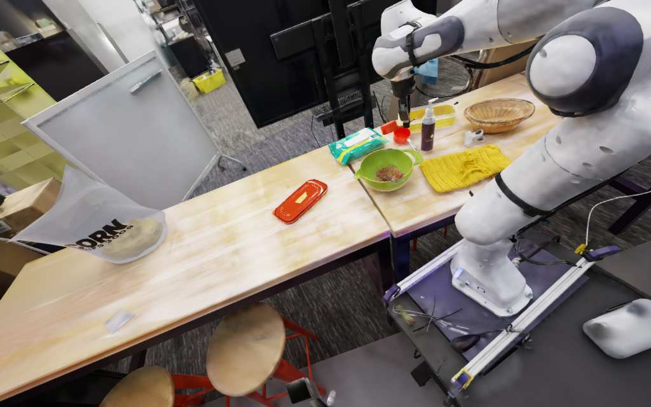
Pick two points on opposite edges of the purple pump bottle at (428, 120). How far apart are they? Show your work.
Physical size ≈ 21.1 cm
Endpoints: (425, 152), (431, 99)
Size in the image = √((431 - 425)² + (152 - 99)²) = 53 px
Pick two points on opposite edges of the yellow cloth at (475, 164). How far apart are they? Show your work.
Physical size ≈ 28.2 cm
Endpoints: (426, 178), (507, 156)
Size in the image = √((507 - 426)² + (178 - 156)²) = 84 px
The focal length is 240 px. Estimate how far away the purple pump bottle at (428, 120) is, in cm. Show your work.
Depth = focal length · physical size / size in the image = 240 · 21.1 / 53 = 95.5 cm
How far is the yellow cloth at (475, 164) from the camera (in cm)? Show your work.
Depth = focal length · physical size / size in the image = 240 · 28.2 / 84 = 80.6 cm
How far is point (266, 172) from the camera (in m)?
1.17
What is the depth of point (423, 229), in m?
0.84
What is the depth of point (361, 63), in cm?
169.9
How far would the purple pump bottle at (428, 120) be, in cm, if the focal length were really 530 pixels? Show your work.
Depth = focal length · physical size / size in the image = 530 · 21.1 / 53 = 211.0 cm
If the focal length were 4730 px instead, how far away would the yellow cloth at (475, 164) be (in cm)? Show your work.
Depth = focal length · physical size / size in the image = 4730 · 28.2 / 84 = 1587.9 cm
